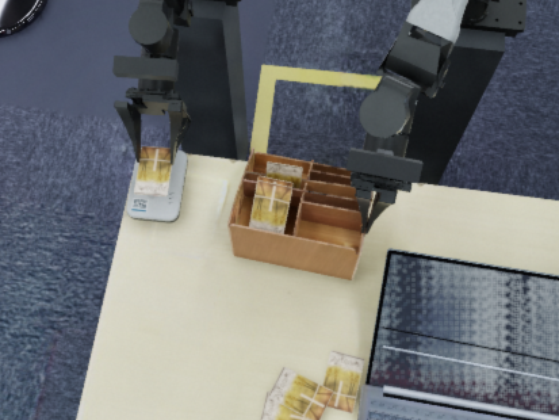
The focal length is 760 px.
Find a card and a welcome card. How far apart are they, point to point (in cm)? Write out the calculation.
Card: at (344, 385), depth ≈ 115.4 cm
Welcome card: at (157, 184), depth ≈ 121.0 cm
Gap in the image plane ≈ 42.3 cm
Depth gap = 121.0 - 115.4 = 5.6 cm
Straight-line distance = sqrt(gap in the image plane^2 + depth gap^2) = sqrt(42.3^2 + 5.6^2) = 42.7 cm
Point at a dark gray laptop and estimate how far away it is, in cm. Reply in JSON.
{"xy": [532, 361], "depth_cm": 108.5}
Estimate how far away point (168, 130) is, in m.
2.155
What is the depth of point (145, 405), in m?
1.152
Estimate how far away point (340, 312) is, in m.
1.196
